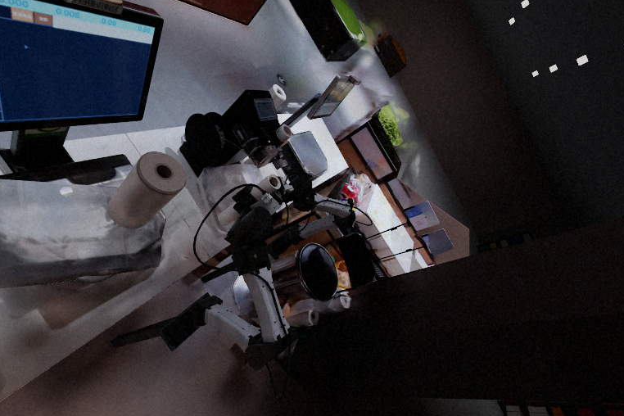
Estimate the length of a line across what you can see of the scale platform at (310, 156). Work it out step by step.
Actual size ≈ 31.8 cm
Opposite edges: (297, 133), (321, 175)
Apparent size = √((321 − 297)² + (175 − 133)²) = 48 px
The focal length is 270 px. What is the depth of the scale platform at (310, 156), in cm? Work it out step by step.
Distance from the camera = focal length × actual size ÷ apparent size = 270 × 31.8 ÷ 48 = 178.9 cm
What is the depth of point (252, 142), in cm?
104.6
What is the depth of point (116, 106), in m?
0.660
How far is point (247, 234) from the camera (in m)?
0.674
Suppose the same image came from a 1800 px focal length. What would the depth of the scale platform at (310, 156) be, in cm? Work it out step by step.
Distance from the camera = focal length × actual size ÷ apparent size = 1800 × 31.8 ÷ 48 = 1192.5 cm
